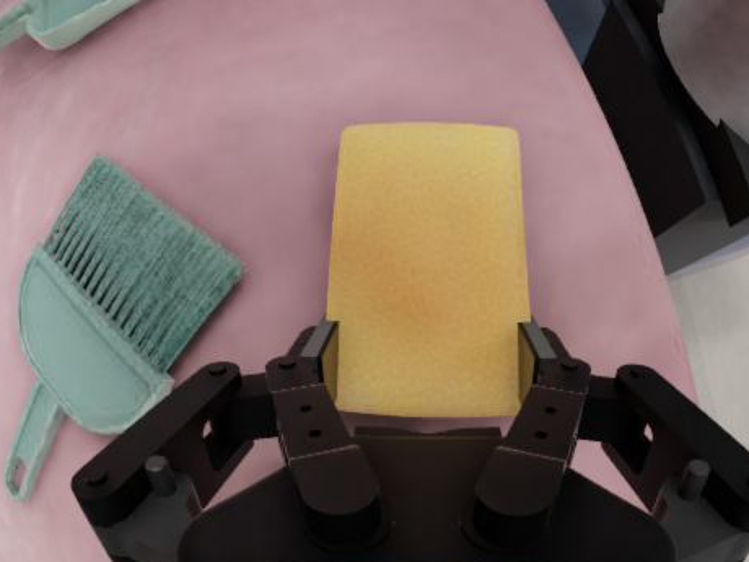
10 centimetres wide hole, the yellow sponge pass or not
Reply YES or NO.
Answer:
YES
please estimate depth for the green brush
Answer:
about 17 centimetres
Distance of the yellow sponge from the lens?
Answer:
about 15 centimetres
